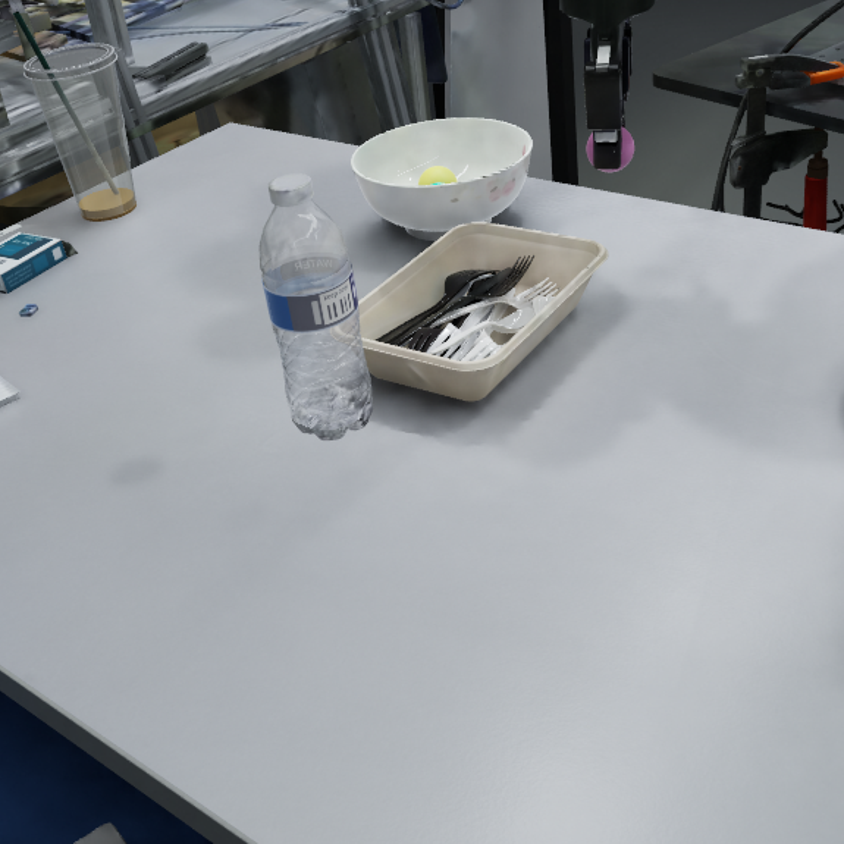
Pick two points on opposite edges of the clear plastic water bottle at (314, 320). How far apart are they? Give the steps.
Physical span: about 6.2 cm
Opposite edges: (273, 329), (359, 312)
Span in the image = sqrt((359 - 273)^2 + (329 - 312)^2) = 88 px
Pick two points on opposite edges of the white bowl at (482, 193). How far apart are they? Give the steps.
Physical span: about 17.0 cm
Opposite edges: (367, 200), (532, 145)
Span in the image = sqrt((532 - 367)^2 + (200 - 145)^2) = 174 px
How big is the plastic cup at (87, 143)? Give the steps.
Physical span: about 16.3 cm
Opposite edges: (74, 77), (104, 221)
Span in the image = sqrt((104 - 74)^2 + (221 - 77)^2) = 147 px
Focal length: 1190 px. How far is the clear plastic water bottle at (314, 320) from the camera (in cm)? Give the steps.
Depth = focal length * physical span / span in the image = 1190 * 6.2 / 88 = 83.8 cm
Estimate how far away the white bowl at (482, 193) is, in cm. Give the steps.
Depth = focal length * physical span / span in the image = 1190 * 17.0 / 174 = 116.3 cm
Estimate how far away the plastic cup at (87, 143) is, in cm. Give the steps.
Depth = focal length * physical span / span in the image = 1190 * 16.3 / 147 = 132.0 cm
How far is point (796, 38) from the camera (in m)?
1.197
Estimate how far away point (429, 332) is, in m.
0.946
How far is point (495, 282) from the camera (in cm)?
102.5
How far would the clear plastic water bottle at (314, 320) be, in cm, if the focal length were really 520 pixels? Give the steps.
Depth = focal length * physical span / span in the image = 520 * 6.2 / 88 = 36.6 cm
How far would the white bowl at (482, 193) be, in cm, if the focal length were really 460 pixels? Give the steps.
Depth = focal length * physical span / span in the image = 460 * 17.0 / 174 = 44.9 cm
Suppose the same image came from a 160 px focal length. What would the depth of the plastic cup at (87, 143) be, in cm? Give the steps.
Depth = focal length * physical span / span in the image = 160 * 16.3 / 147 = 17.7 cm
